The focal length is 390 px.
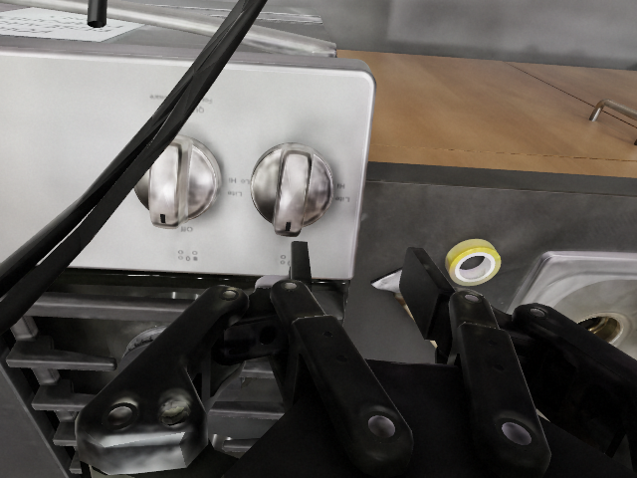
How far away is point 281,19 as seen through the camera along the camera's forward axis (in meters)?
0.703

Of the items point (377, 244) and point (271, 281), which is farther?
point (377, 244)

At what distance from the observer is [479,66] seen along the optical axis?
89.6 cm

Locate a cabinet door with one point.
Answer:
(451,111)

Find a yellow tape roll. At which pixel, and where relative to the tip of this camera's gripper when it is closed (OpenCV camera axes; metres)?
(482,277), offset (0.136, 0.025, 0.197)

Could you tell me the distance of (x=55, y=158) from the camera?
0.748 feet

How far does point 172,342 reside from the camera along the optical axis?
0.090m

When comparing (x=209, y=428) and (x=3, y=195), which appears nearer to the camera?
(x=3, y=195)

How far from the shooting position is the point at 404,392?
89 millimetres

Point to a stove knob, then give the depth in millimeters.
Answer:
[291, 174], 207 millimeters

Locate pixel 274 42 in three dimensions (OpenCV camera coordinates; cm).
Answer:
(-3.7, -16.1, 31.5)

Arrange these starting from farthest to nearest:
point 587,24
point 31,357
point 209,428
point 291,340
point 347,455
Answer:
point 587,24
point 209,428
point 31,357
point 291,340
point 347,455

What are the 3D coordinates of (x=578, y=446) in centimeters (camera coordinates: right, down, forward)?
(5.2, 4.1, 8.0)

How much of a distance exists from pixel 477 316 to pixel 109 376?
404 mm

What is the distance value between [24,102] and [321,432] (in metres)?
0.252

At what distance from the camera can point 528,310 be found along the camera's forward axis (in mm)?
123

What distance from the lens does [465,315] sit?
0.378 ft

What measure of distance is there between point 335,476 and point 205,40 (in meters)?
0.533

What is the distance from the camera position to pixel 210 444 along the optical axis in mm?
76

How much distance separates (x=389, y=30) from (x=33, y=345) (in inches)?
41.66
